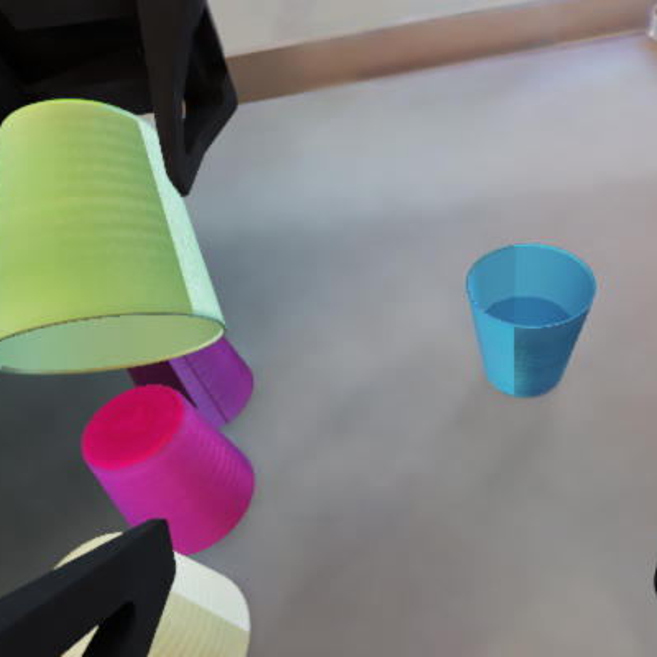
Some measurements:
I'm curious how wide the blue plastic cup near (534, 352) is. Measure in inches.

Edge to edge, the blue plastic cup near (534, 352) spans 2.8 in.

